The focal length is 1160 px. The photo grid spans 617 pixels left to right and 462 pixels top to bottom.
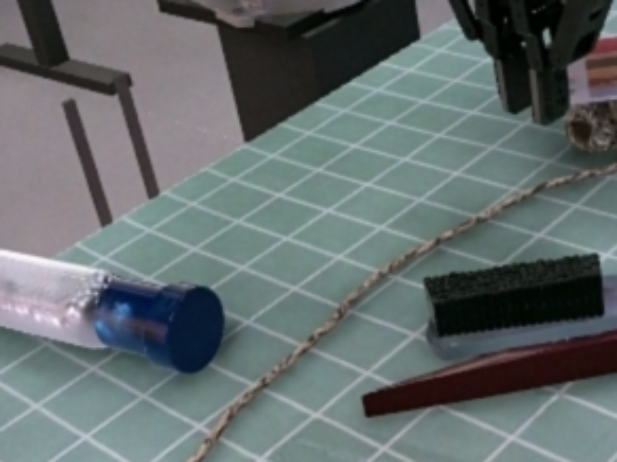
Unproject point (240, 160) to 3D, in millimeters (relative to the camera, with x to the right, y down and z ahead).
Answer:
(-50, -52, 856)

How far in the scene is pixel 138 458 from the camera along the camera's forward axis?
0.58 metres

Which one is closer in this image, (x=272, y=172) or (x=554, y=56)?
(x=554, y=56)

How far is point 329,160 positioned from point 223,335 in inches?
8.26

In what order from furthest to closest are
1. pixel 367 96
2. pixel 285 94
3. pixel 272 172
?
pixel 285 94 > pixel 367 96 > pixel 272 172

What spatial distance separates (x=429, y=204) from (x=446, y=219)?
2.4 centimetres

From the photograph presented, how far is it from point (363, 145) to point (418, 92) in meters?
0.09

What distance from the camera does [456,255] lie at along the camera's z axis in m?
0.69

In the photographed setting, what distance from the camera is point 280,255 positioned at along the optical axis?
730 mm

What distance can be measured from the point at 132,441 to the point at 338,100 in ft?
1.30

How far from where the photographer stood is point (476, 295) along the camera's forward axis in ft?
1.95

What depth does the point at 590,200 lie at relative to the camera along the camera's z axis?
28.20 inches

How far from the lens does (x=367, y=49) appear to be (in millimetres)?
1106

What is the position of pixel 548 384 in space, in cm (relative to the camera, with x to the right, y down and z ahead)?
(11.8, 7.6, 57.1)

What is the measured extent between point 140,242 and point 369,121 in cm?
20.4

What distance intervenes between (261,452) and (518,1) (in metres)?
0.28

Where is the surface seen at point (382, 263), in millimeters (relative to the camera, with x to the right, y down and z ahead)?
(45, 20, 699)

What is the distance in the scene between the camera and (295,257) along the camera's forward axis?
724 mm

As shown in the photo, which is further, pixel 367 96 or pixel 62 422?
pixel 367 96

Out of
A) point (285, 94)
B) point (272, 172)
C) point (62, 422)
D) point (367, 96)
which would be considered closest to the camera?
point (62, 422)

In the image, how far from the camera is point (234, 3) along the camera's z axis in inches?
43.90

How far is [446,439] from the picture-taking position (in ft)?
1.82
